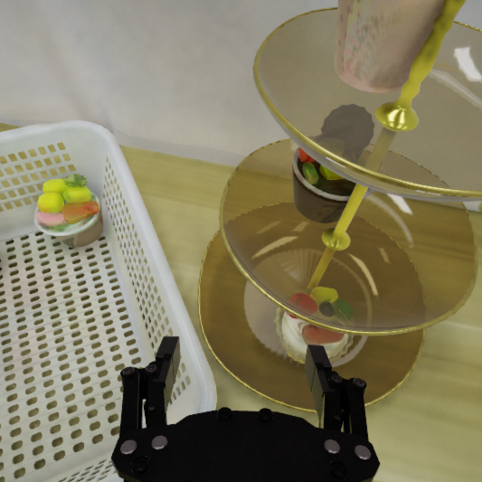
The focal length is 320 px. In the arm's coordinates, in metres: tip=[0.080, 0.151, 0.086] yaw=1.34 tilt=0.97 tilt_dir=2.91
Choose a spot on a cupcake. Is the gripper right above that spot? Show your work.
Cupcake: pixel (69, 208)
Going straight down, the gripper lands at: (232, 396)
Gap right in the image: about -0.181 m
Gap up in the image: about 0.169 m
Image right, in the arm's axes = (cos(yaw), sin(yaw)) = (cos(1.34), sin(1.34)) = (0.229, 0.973)
Image up, in the arm's axes = (-sin(yaw), cos(yaw)) = (-0.973, 0.229)
Move = gap right * image right + gap up * image up = -0.181 * (0.229, 0.973) + 0.169 * (-0.973, 0.229) = (-0.206, -0.137) m
Target = tip + move = (0.080, 0.151) + (-0.206, -0.137) = (-0.126, 0.014) m
Distance to move = sqrt((-0.206)^2 + (-0.137)^2) = 0.247 m
Lined up (within 0.02 m)? 0.247 >= 0.02, so no
